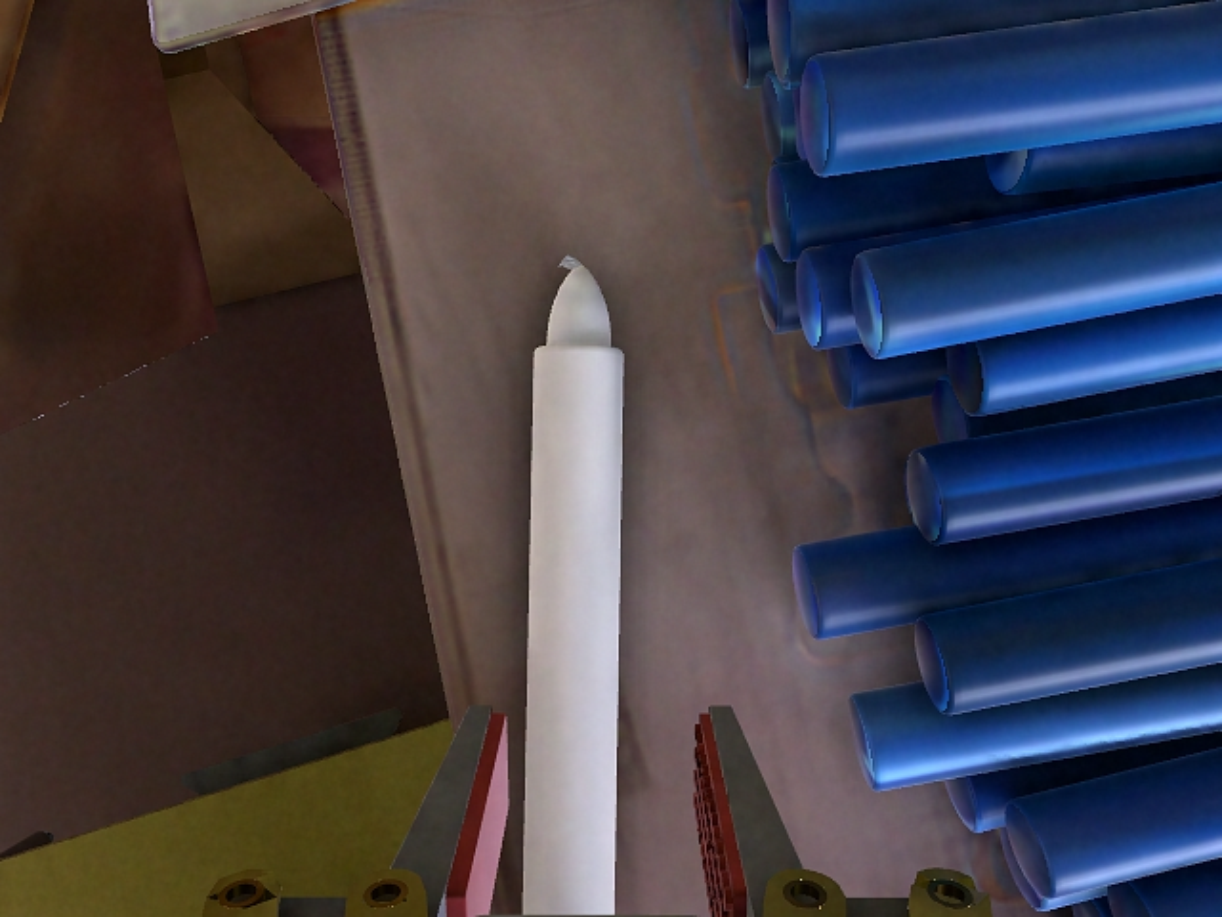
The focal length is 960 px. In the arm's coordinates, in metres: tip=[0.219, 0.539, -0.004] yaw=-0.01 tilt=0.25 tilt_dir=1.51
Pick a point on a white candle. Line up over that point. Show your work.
White candle: at (581, 562)
Spot straight below the gripper: (600, 713)
Error right in the picture ≈ -0.005 m
Error up in the picture ≈ 0.038 m
Picture right, in the arm's axes = (cos(yaw), sin(yaw)) = (cos(-0.01), sin(-0.01)) = (1.000, -0.010)
Picture up, in the arm's axes = (-sin(yaw), cos(yaw)) = (0.010, 1.000)
Move = error right × picture right + error up × picture up = -0.005 × (1.000, -0.010) + 0.038 × (0.010, 1.000) = (-0.005, 0.038) m
Target = tip + move = (0.219, 0.539) + (-0.005, 0.038) = (0.214, 0.577) m
Length of the move = √((-0.005)² + 0.038²) = 0.038 m
Lined up already (within 0.02 m)? 0.038 ≥ 0.02, so no
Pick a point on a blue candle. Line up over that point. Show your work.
Blue candle: at (915, 121)
Spot straight below the gripper: (600, 713)
Error right in the picture ≈ 0.059 m
Error up in the picture ≈ 0.124 m
Picture right, in the arm's axes = (cos(yaw), sin(yaw)) = (cos(-0.01), sin(-0.01)) = (1.000, -0.010)
Picture up, in the arm's axes = (-sin(yaw), cos(yaw)) = (0.010, 1.000)
Move = error right × picture right + error up × picture up = 0.059 × (1.000, -0.010) + 0.124 × (0.010, 1.000) = (0.060, 0.123) m
Target = tip + move = (0.219, 0.539) + (0.060, 0.123) = (0.279, 0.662) m
Length of the move = √(0.060² + 0.123²) = 0.137 m
Lined up already (within 0.02 m)? 0.137 ≥ 0.02, so no
